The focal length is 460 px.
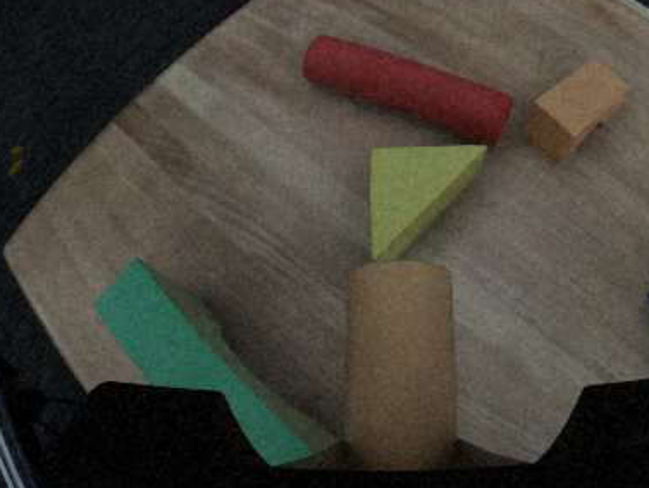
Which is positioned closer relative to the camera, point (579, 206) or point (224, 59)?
point (579, 206)

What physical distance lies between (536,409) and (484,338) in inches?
2.16

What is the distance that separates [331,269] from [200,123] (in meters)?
0.168

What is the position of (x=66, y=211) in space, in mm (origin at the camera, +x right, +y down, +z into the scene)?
(-223, -29, 351)

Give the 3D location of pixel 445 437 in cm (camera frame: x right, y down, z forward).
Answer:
(3.7, 6.1, 13.1)

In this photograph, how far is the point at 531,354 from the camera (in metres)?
0.254

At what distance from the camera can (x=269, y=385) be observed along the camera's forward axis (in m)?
0.274

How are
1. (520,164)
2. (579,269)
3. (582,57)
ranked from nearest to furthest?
(579,269), (520,164), (582,57)

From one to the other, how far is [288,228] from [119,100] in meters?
1.764

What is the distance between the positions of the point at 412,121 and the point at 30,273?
1.103 feet

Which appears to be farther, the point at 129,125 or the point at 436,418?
the point at 129,125

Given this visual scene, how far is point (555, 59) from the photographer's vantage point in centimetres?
32.9

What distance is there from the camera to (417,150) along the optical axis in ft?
0.887

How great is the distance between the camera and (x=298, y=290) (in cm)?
29.3

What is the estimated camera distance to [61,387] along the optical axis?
134.6cm

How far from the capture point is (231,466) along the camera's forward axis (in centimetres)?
4.0

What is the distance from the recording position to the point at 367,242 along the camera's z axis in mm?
297

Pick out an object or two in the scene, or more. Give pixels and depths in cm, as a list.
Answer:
- yellow triangular block [408, 190]: 26.2 cm
- red cylinder [353, 71]: 30.9 cm
- light orange arch block [575, 114]: 26.3 cm
